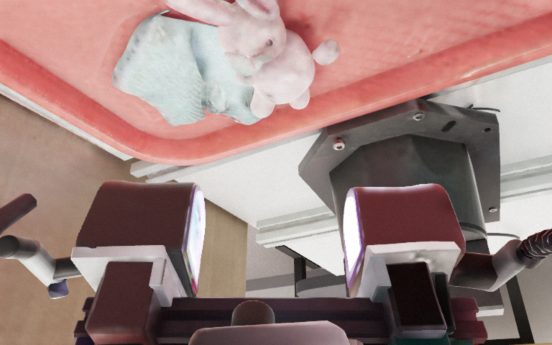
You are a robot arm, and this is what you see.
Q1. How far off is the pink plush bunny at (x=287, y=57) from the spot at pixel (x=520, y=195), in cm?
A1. 32.6

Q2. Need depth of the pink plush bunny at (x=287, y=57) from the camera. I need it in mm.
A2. 226

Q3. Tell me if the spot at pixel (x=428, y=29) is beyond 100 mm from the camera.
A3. Yes

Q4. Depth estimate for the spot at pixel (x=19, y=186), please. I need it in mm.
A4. 310

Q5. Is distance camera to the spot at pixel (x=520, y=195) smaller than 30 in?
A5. Yes

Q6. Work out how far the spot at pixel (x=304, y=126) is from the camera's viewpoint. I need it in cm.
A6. 29.8

